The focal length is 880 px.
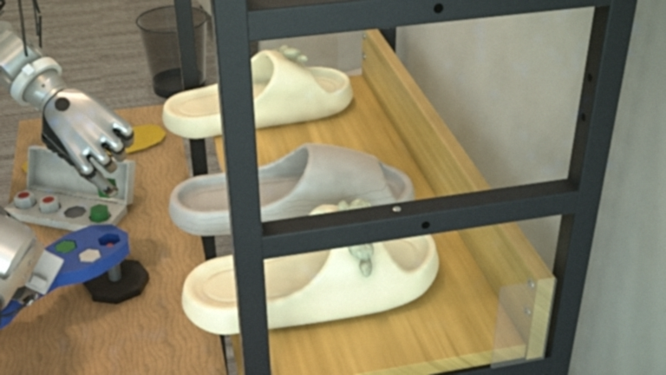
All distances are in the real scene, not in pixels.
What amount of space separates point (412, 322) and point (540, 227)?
0.171 meters

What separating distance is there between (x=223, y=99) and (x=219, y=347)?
0.410 metres

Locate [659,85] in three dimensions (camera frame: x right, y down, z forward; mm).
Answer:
(240, -75, 651)

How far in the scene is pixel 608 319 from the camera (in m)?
0.776

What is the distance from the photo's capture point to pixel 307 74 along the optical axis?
1.144 meters

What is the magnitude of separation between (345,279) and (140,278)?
309 millimetres

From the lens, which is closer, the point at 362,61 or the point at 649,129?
the point at 649,129

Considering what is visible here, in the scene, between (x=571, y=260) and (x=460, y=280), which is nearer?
(x=571, y=260)

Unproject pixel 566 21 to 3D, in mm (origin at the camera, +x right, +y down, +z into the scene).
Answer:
(206, -146, 779)

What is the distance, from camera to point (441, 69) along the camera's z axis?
1.125m

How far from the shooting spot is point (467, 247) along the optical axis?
0.929 meters

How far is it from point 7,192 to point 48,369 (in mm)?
1841

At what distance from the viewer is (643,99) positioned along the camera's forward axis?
67.4 cm

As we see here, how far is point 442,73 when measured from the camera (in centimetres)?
112.4

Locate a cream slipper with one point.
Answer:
(310, 96)

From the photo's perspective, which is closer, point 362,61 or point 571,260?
point 571,260

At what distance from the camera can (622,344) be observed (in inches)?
29.81

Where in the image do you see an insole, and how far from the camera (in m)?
(107, 260), 0.965 m

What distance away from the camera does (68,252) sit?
97.1 centimetres
